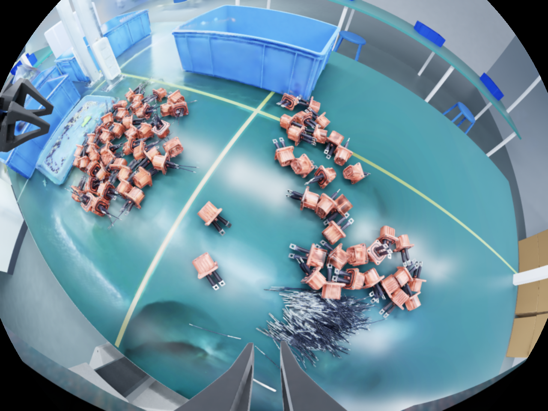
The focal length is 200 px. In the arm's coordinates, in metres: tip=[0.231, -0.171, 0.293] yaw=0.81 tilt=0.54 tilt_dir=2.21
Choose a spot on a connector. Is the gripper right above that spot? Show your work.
Connector: pixel (357, 172)
Spot straight below the gripper: (257, 305)
Offset right in the picture: about 0.203 m
Offset up in the picture: about 0.258 m
Picture right, in the arm's axes = (cos(yaw), sin(yaw)) = (cos(0.81), sin(0.81)) = (0.689, 0.724)
Picture up, in the arm's axes = (-sin(yaw), cos(yaw)) = (-0.724, 0.689)
Move = offset right * picture right + offset up * picture up = 0.203 * (0.689, 0.724) + 0.258 * (-0.724, 0.689) = (-0.047, 0.325) m
Target = tip + move = (0.231, -0.171) + (-0.047, 0.325) = (0.184, 0.154) m
Distance to move = sqrt((-0.047)^2 + 0.325^2) = 0.328 m
Lined up (within 0.02 m)? 0.328 >= 0.02, so no
